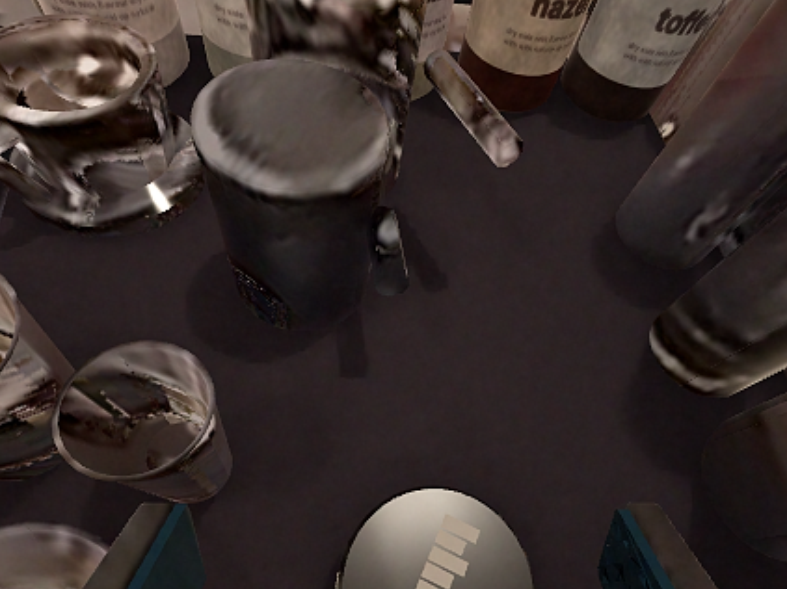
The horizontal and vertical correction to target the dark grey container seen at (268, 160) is 4.1 cm to the left and 6.1 cm up.
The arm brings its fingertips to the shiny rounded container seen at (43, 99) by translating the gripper 16.1 cm to the left, 8.0 cm up and 18.2 cm forward.
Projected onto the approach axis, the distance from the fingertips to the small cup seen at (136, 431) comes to 7.1 cm.
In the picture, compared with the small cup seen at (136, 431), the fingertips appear lower.
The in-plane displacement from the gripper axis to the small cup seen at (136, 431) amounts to 9.1 cm to the left and 2.5 cm down.
